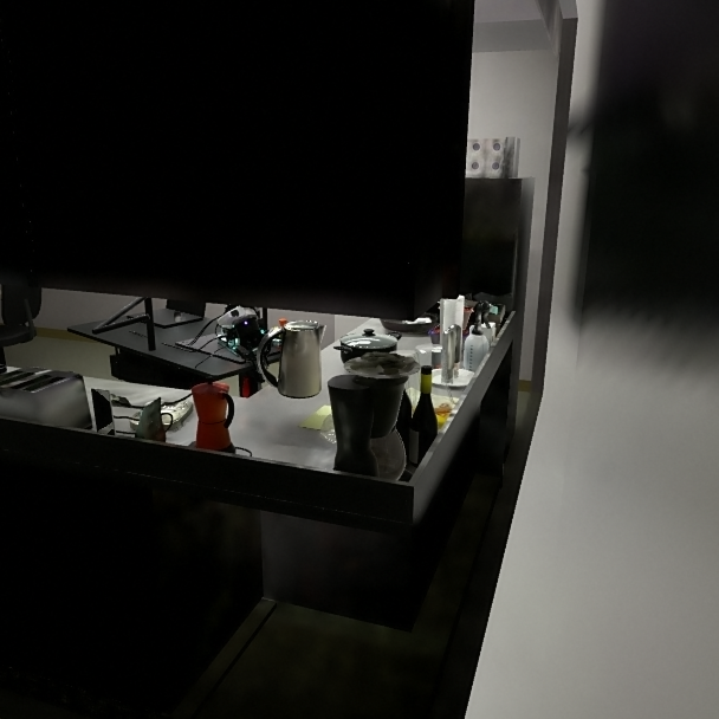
- What's the straight distance from the black coffee maker at 364,397 over to the steel kettle at 298,347? Reply in plain English.
- It comes to 58 cm.
- What's the range from the camera to the steel kettle at 298,347? Reply in plain English.
- It's about 209 cm away.
- Please give distance of the coffee filter at 373,361 from pixel 453,39. Reply in plain English.
- Around 77 cm.
- Next, the distance between the red moka pot at 218,399 and pixel 235,44. Reply in plain English.
- 88 cm
- From where the camera is, is the black coffee maker at 364,397 the more distant one compared to pixel 428,328?
- No
